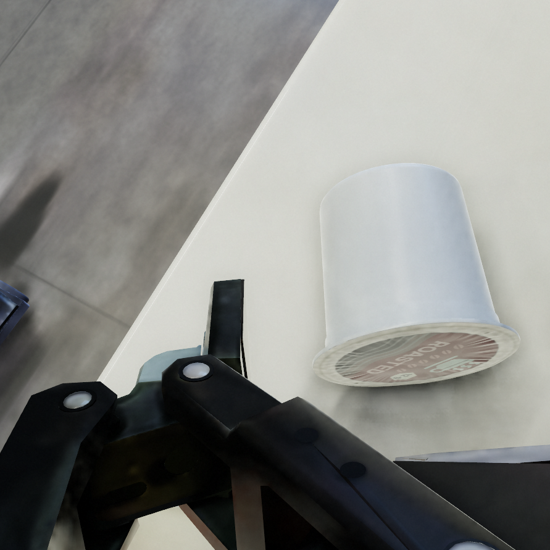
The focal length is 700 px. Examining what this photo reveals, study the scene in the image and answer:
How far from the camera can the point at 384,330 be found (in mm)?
155

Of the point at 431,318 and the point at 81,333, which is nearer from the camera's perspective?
the point at 431,318

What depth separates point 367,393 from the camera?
197mm

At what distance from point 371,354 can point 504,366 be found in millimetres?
52

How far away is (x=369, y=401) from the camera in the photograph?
0.20 meters

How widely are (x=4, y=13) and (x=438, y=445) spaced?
129.3cm

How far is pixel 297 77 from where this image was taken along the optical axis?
0.745 ft

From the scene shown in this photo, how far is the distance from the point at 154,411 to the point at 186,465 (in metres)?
0.01

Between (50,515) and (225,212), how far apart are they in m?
0.14

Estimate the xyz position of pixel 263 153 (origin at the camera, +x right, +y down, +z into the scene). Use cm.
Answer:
(-0.4, -3.8, 21.9)

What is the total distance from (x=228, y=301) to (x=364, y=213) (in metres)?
0.05

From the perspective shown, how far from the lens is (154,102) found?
3.949 feet

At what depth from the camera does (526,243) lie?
0.21 metres

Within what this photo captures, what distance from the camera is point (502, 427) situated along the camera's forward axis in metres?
0.19

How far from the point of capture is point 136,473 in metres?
0.11

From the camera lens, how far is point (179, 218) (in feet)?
3.74

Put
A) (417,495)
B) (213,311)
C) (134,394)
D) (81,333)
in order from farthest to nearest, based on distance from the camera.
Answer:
(81,333), (213,311), (134,394), (417,495)

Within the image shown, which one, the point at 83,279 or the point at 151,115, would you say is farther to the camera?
the point at 151,115

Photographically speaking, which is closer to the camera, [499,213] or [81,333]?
[499,213]

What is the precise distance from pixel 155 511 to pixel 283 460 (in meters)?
0.04

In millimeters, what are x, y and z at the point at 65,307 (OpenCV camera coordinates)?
(-327, 50, 1096)

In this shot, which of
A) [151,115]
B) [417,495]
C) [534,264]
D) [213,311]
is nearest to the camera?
[417,495]

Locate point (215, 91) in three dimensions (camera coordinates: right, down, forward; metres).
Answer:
(-0.103, -0.315, 1.211)
